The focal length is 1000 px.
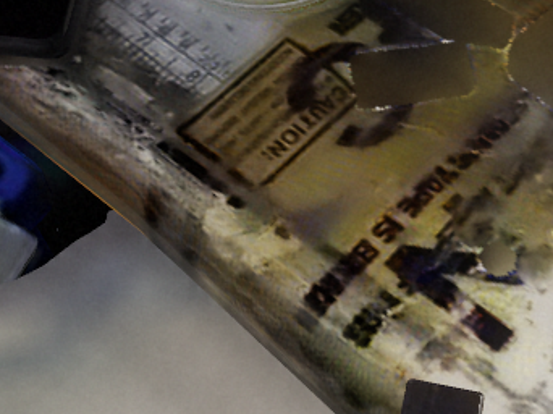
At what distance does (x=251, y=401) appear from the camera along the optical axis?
383mm

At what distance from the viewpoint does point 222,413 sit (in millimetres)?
383

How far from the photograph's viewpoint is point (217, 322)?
0.407 meters

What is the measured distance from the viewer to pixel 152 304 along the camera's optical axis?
16.41 inches

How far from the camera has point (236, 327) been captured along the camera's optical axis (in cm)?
40.5

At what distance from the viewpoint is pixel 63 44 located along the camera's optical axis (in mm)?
364

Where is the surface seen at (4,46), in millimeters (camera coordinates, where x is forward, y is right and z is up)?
(365, -95, 56)

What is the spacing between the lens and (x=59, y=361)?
40.8 centimetres

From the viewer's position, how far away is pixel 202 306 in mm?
413

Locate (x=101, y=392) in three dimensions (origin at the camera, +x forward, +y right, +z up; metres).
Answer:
(0.396, -0.069, -0.073)

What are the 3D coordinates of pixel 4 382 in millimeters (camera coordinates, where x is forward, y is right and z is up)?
(408, -109, -71)

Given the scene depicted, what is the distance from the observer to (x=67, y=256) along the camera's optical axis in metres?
0.446

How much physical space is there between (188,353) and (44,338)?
2.46 inches
